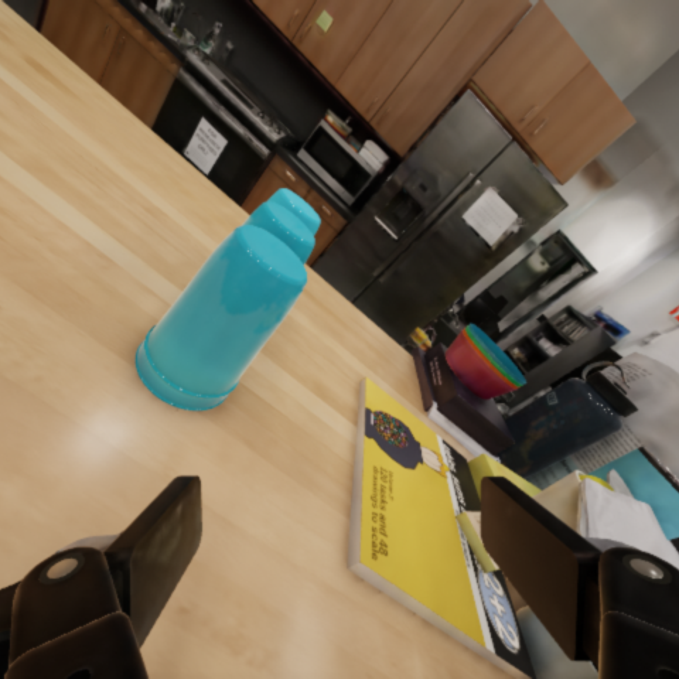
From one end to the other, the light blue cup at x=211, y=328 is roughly 13.0 centimeters.
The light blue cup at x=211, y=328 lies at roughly 19.4 centimeters from the camera.
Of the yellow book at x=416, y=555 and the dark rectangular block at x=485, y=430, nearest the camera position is the yellow book.
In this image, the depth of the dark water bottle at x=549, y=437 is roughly 49.8 centimeters.
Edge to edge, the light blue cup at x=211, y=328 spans 5.9 centimeters.
